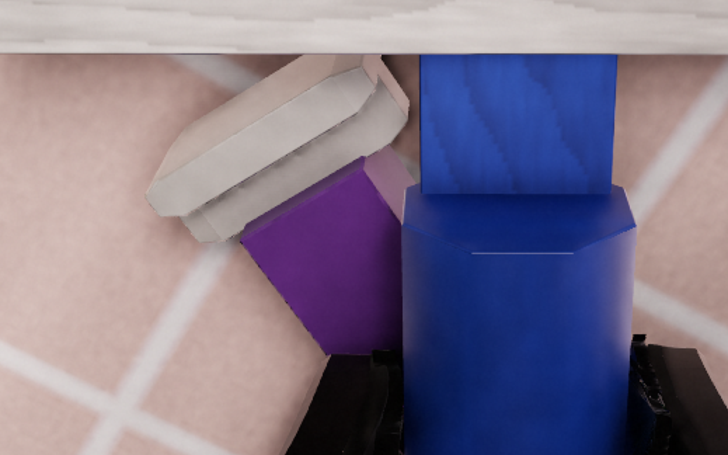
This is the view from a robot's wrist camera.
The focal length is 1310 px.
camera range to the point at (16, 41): 12 centimeters
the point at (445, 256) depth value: 11 centimeters
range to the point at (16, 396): 17 centimeters
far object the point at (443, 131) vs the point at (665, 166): The point at (665, 166)
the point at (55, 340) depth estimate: 17 centimeters
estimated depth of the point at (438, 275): 11 centimeters
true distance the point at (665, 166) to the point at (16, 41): 8 centimeters
